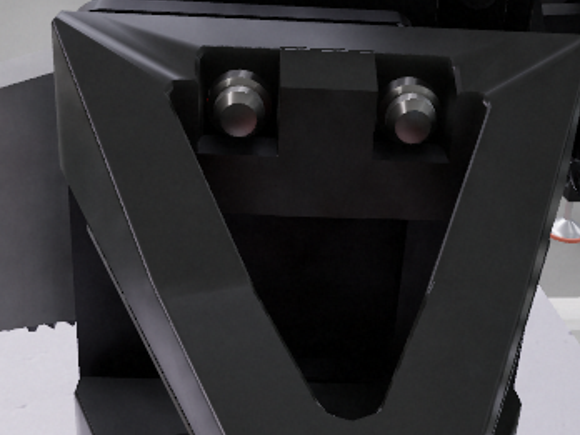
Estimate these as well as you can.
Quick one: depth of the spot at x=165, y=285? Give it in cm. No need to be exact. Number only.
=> 10
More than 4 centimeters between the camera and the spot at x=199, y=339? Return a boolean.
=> true
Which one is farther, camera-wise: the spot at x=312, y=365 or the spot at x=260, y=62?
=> spot at x=312, y=365
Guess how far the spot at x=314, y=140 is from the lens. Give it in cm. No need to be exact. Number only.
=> 13
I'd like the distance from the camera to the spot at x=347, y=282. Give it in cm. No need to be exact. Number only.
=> 16
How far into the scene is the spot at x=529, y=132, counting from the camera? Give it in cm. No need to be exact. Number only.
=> 12
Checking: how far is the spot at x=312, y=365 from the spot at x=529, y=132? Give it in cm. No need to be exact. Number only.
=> 6
